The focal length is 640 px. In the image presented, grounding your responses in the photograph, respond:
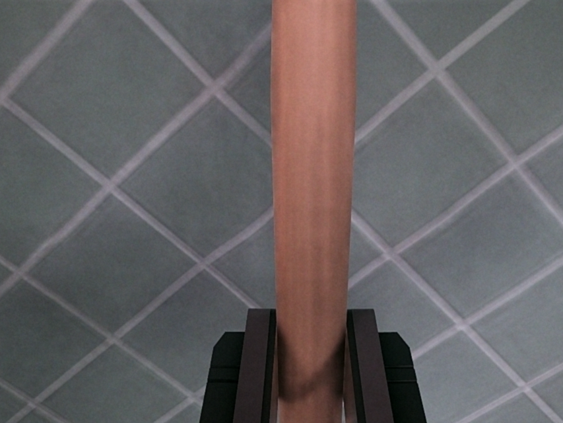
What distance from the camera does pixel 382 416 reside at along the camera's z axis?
0.117 meters

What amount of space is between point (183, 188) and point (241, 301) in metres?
0.047

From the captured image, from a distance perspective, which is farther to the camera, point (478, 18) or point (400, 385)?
point (478, 18)

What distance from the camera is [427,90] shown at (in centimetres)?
18.2

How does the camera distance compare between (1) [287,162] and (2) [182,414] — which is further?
(2) [182,414]

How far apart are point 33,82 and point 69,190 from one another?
3.5cm

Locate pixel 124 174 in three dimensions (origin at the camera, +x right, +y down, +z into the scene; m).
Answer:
(-0.048, -0.011, 0.199)

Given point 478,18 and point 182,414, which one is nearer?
point 478,18

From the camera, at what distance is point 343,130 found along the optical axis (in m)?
0.112

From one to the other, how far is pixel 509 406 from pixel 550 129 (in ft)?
0.370

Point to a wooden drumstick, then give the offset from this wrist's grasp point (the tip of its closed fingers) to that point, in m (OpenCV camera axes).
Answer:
(305,357), offset (-0.002, -0.002, -0.009)

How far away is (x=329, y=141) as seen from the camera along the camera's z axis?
11.1 cm

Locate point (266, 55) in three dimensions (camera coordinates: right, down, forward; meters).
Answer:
(-0.004, -0.043, 0.176)

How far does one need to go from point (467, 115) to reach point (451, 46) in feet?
0.070

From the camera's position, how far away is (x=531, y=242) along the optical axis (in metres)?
0.205

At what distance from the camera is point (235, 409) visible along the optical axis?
11.9cm

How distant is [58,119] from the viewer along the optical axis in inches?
7.51

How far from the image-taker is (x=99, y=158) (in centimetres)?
19.7
